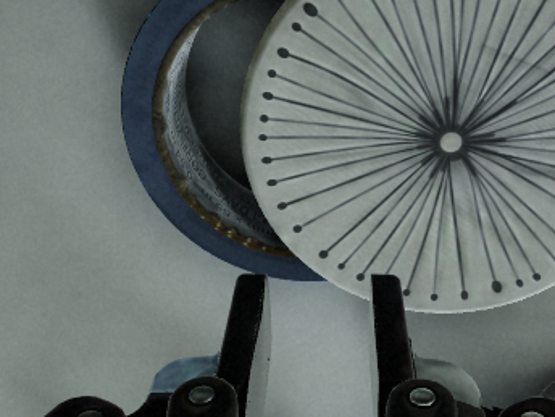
Prompt: Between the blue tape roll seen at (152, 62) and the point at (8, 191), which is further from where the shot was taken?
Response: the point at (8, 191)

Prompt: Between the point at (412, 210) and the point at (108, 110), which is further from where the shot was taken?
Response: the point at (108, 110)

Prompt: Range to the point at (28, 42)? (Unit: cm)
Response: 22.4 cm

Prompt: Looking at this photo, what's the depth of the point at (292, 196)? (Unit: cm)
Response: 19.7 cm

Prompt: The point at (325, 204) is how far from the camera? (Unit: cm)
Response: 19.7 cm

